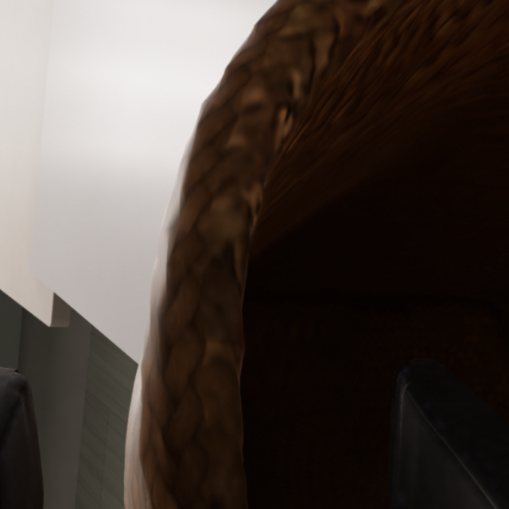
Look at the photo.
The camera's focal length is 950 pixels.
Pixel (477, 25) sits 201 mm from the camera.
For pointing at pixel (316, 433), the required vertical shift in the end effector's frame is down.
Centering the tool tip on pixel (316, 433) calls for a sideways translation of 44 mm to the right.
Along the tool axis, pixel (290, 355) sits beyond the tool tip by 219 mm.
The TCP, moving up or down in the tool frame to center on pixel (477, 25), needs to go 31 mm up.
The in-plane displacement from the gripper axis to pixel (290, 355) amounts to 35 mm to the right and 123 mm down.
